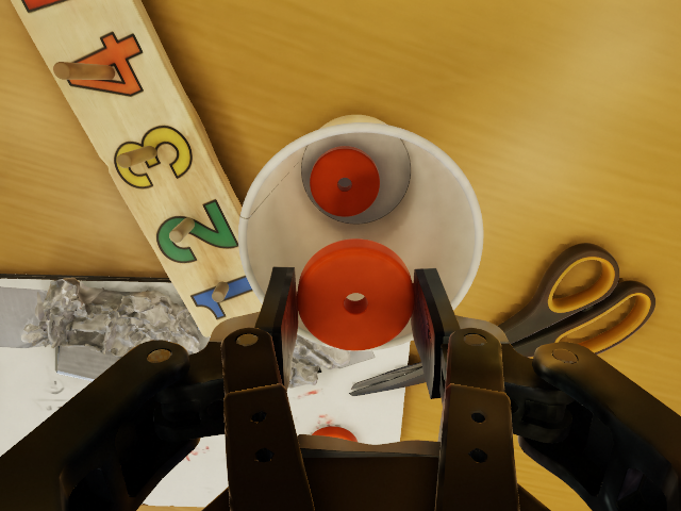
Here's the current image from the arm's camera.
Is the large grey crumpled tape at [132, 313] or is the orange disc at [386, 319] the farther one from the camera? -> the large grey crumpled tape
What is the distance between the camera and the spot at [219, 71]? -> 251 mm
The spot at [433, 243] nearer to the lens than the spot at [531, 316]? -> yes
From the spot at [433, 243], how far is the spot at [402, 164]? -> 64 mm
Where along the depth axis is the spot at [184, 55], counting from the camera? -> 248 mm
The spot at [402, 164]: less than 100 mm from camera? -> no
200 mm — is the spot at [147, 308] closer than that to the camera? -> no
